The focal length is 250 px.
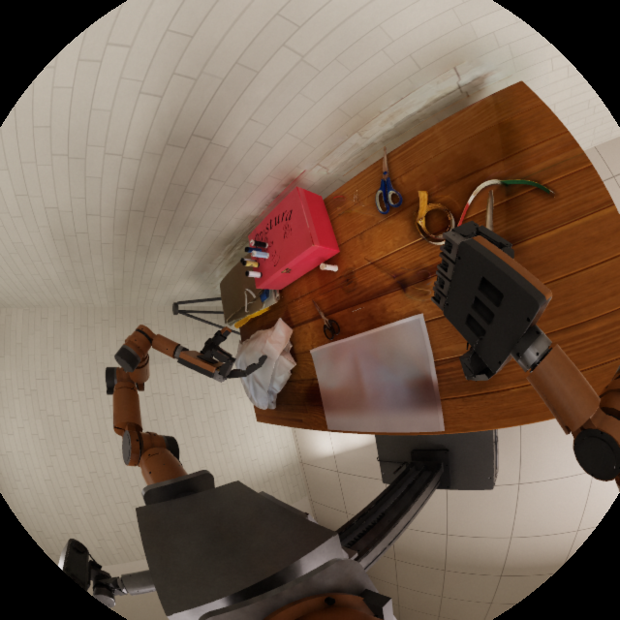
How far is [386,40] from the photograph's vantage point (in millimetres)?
280

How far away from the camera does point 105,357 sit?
1.266 m

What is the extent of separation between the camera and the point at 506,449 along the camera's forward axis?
2.762ft

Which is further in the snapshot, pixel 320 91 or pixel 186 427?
pixel 186 427

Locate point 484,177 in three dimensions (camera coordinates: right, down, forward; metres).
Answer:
(0.376, -0.284, 0.386)

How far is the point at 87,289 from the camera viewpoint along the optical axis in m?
1.028

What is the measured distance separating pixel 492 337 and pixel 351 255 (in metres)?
0.483

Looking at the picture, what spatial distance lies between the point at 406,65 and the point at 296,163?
43.8 centimetres

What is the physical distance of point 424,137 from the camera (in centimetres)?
47.4

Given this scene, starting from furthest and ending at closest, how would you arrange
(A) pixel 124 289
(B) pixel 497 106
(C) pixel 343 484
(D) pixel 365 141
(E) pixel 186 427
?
(C) pixel 343 484 → (E) pixel 186 427 → (A) pixel 124 289 → (D) pixel 365 141 → (B) pixel 497 106

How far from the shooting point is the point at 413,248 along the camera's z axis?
1.748ft

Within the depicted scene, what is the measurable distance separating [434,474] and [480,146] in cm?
99.2

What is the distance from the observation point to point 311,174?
73.8 centimetres

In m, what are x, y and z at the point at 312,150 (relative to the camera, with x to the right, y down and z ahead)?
(0.007, -0.470, 0.628)

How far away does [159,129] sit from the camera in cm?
40.9

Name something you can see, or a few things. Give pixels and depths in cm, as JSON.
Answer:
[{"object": "pink sewing box", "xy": [291, 249], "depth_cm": 69.1}, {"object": "coiled measuring tape", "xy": [423, 209], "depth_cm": 48.0}, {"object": "blue handled scissors", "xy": [385, 172], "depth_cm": 56.1}, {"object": "whitish rectangular sheet", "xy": [380, 365], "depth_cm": 60.1}]

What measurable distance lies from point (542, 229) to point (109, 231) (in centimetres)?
127.6

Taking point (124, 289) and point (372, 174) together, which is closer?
point (372, 174)
